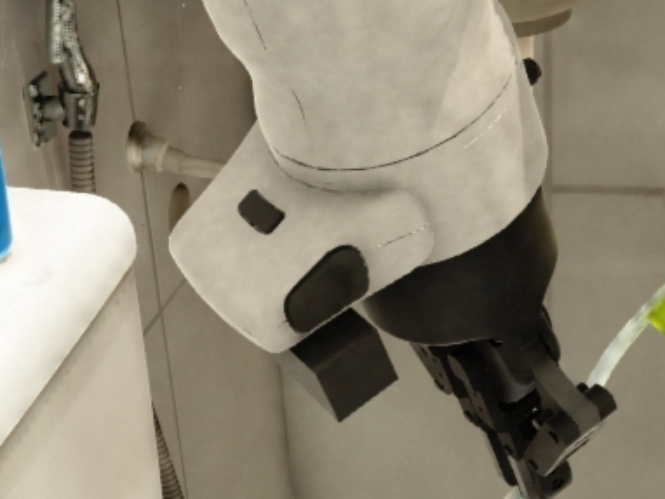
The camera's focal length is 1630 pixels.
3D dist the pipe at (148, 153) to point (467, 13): 65.7 cm
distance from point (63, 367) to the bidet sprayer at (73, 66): 30.7 cm
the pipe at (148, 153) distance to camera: 113.3 cm
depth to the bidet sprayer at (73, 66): 96.1 cm
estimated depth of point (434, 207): 52.2 cm
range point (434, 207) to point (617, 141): 82.7 cm
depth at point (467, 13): 49.7 cm
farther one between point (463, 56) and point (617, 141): point (617, 141)
